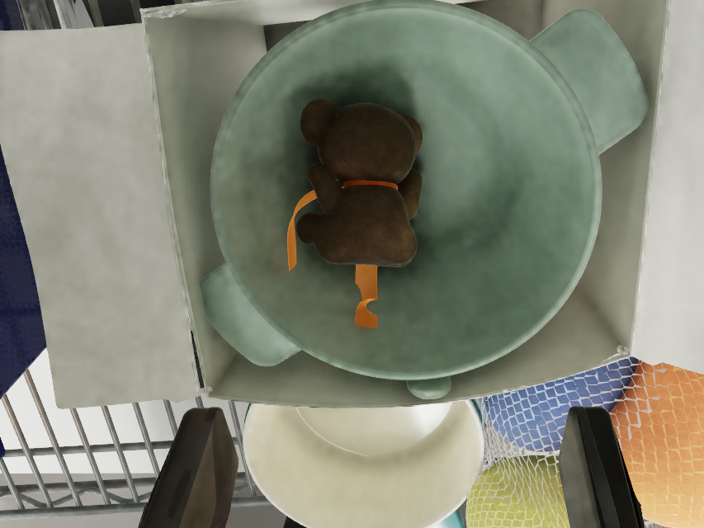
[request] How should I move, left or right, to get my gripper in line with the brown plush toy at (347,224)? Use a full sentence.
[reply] In this image, the brown plush toy at (347,224) sits on the gripper's left.
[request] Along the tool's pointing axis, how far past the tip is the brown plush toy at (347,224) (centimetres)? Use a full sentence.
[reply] Projected onto the approach axis, the distance from the fingertips to the brown plush toy at (347,224) comes to 7.8 centimetres.
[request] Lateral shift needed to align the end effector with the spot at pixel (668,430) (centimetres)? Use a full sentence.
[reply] The side-to-side move that centers the gripper on the spot at pixel (668,430) is 10.7 centimetres right.
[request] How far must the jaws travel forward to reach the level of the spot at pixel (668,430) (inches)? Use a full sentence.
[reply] The forward offset of the spot at pixel (668,430) from the gripper's fingertips along the gripper's pointing direction is 2.6 inches.
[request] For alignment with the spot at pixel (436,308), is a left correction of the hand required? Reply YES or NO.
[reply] NO
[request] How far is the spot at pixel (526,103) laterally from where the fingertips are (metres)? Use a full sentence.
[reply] Measured left/right from the fingertips, the spot at pixel (526,103) sits 0.041 metres right.
